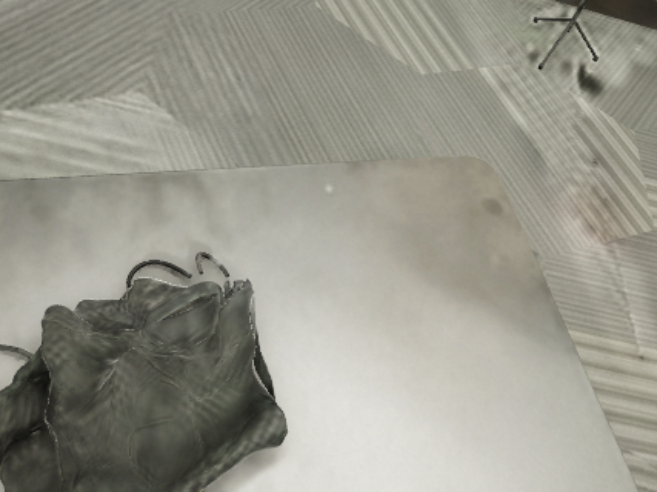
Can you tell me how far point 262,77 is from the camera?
5.344 feet

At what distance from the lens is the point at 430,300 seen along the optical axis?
37.6 cm

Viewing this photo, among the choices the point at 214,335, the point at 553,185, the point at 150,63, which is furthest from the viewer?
the point at 553,185

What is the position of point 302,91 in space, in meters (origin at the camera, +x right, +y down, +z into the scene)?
(-0.069, -0.404, 1.638)

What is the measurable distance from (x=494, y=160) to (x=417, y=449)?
1444mm

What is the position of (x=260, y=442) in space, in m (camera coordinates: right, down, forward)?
(-0.031, 0.090, 0.287)

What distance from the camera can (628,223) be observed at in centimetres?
167.6

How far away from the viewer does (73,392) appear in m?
0.277

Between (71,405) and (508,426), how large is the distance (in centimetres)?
22.6

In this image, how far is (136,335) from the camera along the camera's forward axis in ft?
0.965

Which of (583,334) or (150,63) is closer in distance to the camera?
(583,334)

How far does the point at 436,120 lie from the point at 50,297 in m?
1.493

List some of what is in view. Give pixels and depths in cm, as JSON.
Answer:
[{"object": "black cloth bag", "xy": [100, 422], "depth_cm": 27.1}]

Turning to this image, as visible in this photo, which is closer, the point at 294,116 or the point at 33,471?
the point at 33,471

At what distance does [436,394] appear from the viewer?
346mm

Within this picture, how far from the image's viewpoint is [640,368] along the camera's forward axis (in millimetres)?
1443

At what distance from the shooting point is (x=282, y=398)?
324 millimetres

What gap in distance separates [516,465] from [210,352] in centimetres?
17.4
